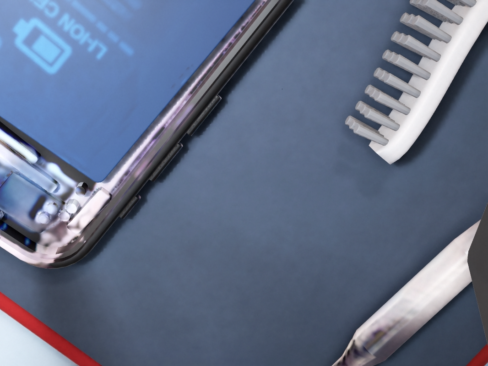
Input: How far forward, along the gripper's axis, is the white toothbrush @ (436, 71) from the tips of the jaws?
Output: 33mm
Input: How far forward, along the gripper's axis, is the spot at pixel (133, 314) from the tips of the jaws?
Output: 24mm
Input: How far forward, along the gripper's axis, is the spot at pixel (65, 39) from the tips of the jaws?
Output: 40mm
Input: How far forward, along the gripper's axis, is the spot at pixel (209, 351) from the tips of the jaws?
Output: 20mm
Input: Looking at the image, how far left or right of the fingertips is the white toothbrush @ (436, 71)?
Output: Right: 44mm
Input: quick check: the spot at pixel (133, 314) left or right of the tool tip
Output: Left
